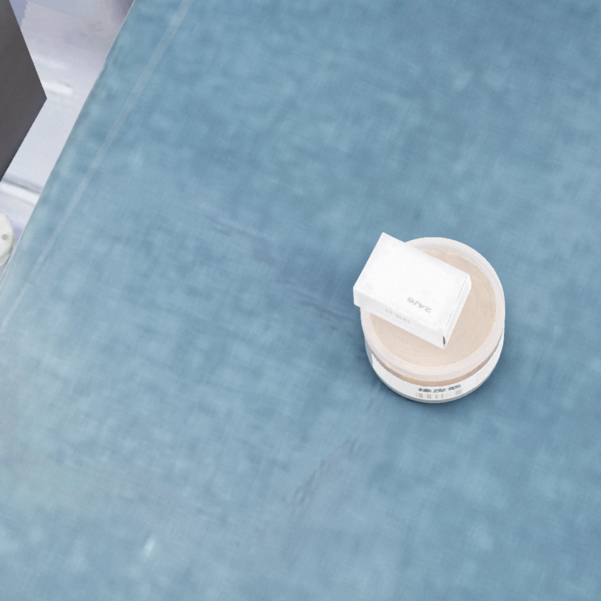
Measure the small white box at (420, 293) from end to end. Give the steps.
True span ≈ 6.0 cm
Edges: (364, 265), (460, 313)
Span in pixels = √((460 - 364)² + (313 - 265)²) = 107 px
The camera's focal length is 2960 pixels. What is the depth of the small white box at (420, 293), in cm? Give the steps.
Distance = focal length · true span / span in pixels = 2960 · 6.0 / 107 = 166.0 cm
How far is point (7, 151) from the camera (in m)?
2.142
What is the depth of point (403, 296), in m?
1.665
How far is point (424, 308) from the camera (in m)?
1.662
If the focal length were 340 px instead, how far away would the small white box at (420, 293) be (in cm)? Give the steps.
Distance = focal length · true span / span in pixels = 340 · 6.0 / 107 = 19.1 cm
